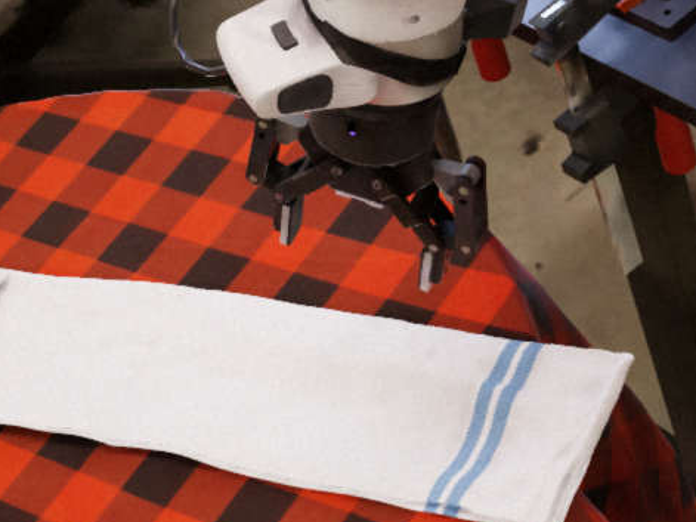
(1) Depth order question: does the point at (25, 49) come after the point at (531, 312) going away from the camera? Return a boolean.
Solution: True
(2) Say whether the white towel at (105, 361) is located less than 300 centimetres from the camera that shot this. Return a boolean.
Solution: True
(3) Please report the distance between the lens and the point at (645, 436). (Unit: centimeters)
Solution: 148 centimetres.
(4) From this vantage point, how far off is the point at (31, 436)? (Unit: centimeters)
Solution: 135 centimetres.
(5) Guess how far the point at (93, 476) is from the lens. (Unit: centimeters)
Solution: 130 centimetres.
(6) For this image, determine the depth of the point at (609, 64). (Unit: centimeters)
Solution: 135 centimetres.
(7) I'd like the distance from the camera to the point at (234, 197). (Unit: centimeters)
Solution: 146 centimetres.
